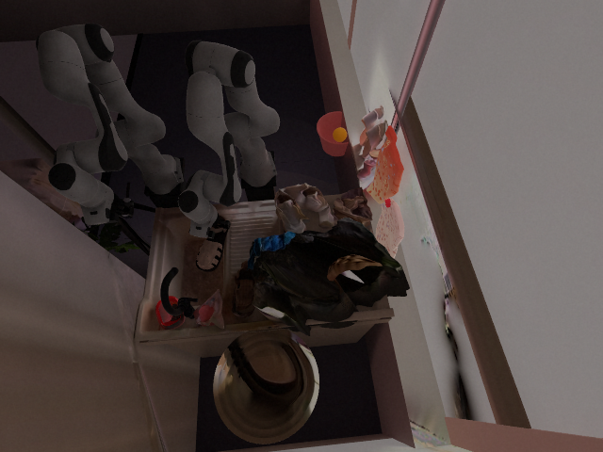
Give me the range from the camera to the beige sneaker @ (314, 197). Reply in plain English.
1.43 metres from the camera.

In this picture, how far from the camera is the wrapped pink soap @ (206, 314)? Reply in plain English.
The camera is 1.25 metres from the wrapped pink soap @ (206, 314).

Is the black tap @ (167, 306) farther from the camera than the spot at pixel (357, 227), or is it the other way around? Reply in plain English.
My answer is the spot at pixel (357, 227).

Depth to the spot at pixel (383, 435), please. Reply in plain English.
1.72 metres, roughly.

